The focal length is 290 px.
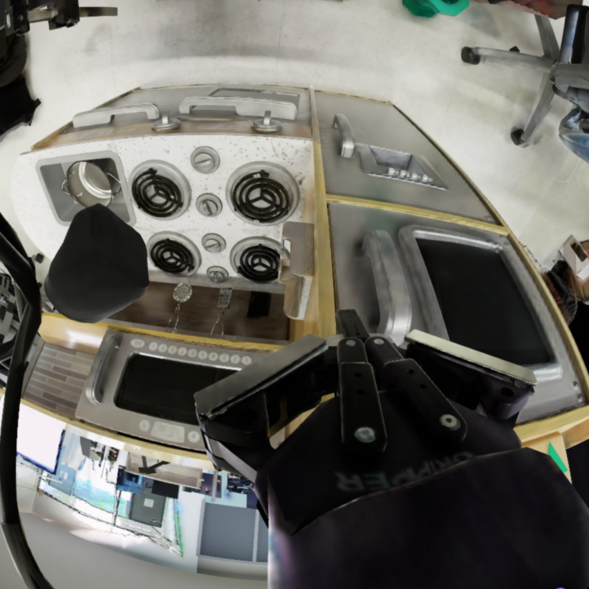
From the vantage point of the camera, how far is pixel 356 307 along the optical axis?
213mm

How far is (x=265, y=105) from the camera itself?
0.485 metres

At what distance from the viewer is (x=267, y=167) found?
0.451 meters

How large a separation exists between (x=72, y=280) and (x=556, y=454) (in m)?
0.299

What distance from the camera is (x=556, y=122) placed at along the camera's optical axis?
0.708 m

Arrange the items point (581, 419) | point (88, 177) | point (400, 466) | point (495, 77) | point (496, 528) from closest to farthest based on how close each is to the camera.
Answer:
point (496, 528), point (400, 466), point (581, 419), point (88, 177), point (495, 77)

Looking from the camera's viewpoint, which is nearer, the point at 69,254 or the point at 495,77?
the point at 69,254

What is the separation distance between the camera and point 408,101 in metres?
0.796

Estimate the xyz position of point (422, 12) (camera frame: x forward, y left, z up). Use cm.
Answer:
(53.4, -39.5, 85.2)

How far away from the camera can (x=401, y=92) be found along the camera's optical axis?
77.6cm

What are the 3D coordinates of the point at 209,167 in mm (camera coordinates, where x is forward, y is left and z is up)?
(452, 144, 215)

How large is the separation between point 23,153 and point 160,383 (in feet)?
1.951

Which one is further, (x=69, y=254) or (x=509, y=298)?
(x=509, y=298)

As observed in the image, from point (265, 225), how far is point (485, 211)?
1.269 feet

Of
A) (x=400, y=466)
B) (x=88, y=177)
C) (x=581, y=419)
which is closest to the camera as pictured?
(x=400, y=466)

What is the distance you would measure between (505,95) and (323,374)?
1221 millimetres

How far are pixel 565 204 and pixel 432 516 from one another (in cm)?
174.3

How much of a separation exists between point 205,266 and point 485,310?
1.886 feet

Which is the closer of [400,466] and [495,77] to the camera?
[400,466]

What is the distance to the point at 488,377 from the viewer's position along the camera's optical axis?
92mm

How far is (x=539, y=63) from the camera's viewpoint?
486 mm

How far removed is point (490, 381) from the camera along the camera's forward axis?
3.53 inches

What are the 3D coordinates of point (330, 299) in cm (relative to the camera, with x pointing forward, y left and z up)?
(21.4, -2.7, -0.4)
